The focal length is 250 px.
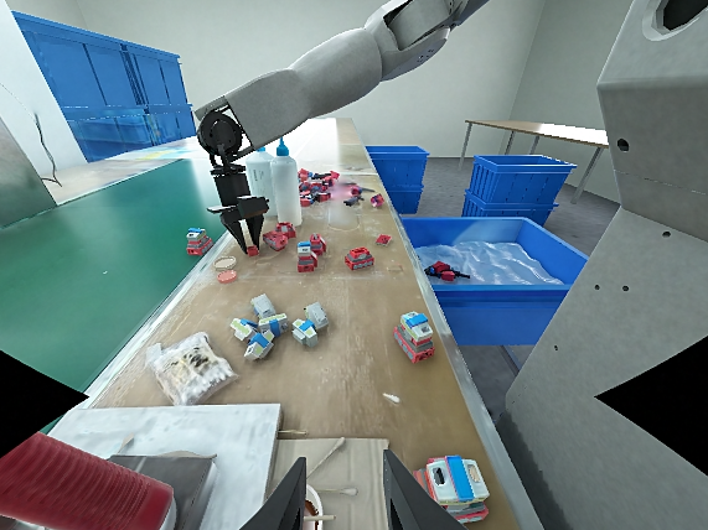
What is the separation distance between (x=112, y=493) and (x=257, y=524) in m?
0.073

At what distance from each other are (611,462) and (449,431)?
118mm

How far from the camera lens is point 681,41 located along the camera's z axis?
11.9cm

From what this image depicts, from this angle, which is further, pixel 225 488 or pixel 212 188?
pixel 212 188

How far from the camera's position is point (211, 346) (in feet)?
1.066

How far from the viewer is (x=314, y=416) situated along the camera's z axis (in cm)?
26.1

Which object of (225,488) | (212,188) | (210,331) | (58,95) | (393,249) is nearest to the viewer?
(225,488)

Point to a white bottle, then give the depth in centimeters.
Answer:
(287,167), 54.2 centimeters

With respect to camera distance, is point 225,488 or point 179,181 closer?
point 225,488

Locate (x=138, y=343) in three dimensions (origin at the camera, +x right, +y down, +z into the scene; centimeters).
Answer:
(-28.5, 10.1, 32.3)

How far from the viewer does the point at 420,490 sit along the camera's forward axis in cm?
7.5

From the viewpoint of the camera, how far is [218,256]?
1.651 feet

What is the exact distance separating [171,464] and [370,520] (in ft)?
0.503

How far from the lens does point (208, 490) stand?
0.190 metres

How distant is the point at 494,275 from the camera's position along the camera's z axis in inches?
32.32

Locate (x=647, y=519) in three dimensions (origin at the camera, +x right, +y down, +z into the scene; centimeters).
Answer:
(20.1, 17.5, 19.3)

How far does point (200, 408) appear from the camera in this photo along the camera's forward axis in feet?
0.805

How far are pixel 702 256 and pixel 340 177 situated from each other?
3.204 ft
